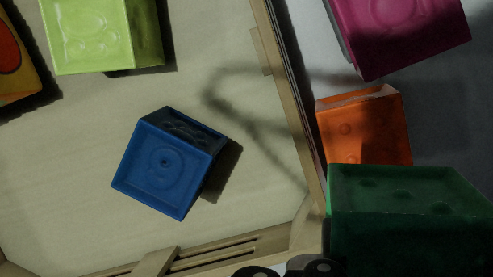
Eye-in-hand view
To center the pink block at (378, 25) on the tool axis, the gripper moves 0.2 centimeters left and 8.4 centimeters up.
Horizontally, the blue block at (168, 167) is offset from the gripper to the left.
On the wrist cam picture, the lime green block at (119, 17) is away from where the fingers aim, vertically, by 9.2 centimeters up.
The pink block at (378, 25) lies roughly 10.1 centimeters from the fingertips.
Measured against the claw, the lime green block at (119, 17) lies left.
